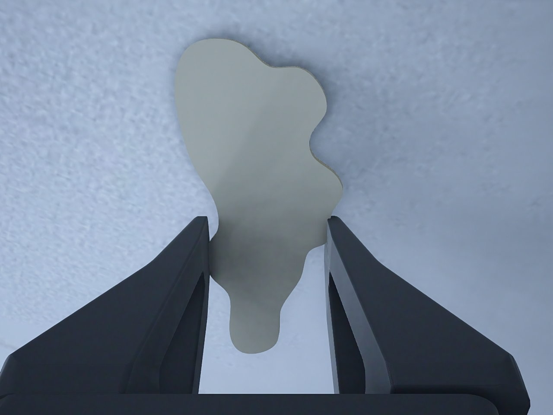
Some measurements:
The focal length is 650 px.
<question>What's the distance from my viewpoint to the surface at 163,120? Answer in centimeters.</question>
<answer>Approximately 17.7 centimeters</answer>
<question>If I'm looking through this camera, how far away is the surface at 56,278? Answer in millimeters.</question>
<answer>Approximately 226 millimeters</answer>
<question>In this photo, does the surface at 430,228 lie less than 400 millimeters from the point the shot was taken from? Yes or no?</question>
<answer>Yes</answer>
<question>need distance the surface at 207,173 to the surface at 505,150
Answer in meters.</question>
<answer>Approximately 0.077 meters</answer>
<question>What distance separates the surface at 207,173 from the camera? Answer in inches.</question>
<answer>Approximately 6.3 inches</answer>
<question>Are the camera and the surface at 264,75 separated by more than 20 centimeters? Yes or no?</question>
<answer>No</answer>
